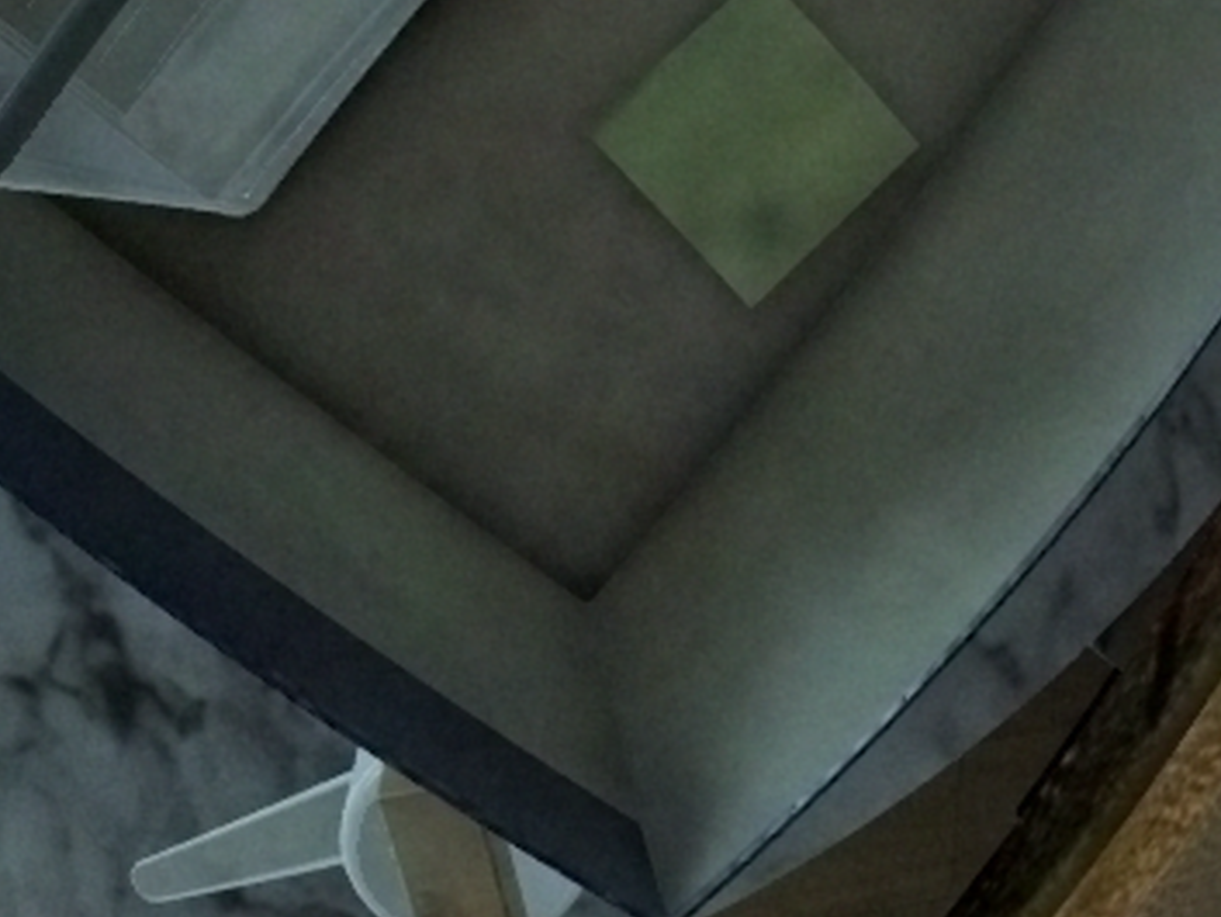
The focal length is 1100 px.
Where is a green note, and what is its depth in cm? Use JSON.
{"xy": [762, 81], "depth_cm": 20.4}
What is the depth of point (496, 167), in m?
0.206
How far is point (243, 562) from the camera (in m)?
0.121
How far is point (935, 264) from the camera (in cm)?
18.1
